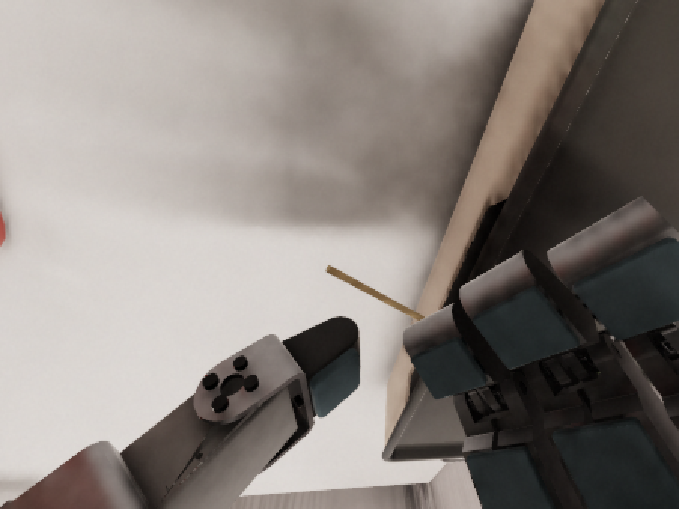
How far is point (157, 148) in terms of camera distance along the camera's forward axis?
163mm

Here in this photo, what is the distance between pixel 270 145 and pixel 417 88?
8.3 centimetres

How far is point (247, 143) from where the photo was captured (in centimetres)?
15.7

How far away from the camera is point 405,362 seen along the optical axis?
0.762ft

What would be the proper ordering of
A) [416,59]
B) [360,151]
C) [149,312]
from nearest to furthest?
[416,59]
[360,151]
[149,312]

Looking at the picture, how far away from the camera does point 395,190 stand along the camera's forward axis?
0.553ft

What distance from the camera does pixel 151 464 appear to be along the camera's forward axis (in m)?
0.085

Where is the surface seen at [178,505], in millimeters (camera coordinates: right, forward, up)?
(-33, 81, -55)

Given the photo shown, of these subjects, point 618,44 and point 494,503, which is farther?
point 494,503

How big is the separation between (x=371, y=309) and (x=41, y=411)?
1.114ft

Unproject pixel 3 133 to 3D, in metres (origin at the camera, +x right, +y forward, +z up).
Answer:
(-0.154, 0.165, 0.062)

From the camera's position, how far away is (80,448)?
41.8cm

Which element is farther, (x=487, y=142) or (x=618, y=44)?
(x=487, y=142)

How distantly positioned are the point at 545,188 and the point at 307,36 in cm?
12.2

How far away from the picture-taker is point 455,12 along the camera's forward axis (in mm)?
107

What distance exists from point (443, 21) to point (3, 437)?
0.550m

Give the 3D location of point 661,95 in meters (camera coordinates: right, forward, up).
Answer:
(0.111, 0.071, 0.054)

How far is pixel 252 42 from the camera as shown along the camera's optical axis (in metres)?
0.125

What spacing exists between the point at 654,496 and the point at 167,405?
38.6cm

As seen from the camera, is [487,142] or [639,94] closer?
[639,94]

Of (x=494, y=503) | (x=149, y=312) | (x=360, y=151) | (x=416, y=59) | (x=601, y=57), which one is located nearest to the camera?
(x=601, y=57)

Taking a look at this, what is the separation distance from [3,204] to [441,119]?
24.4 centimetres

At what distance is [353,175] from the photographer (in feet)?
0.538
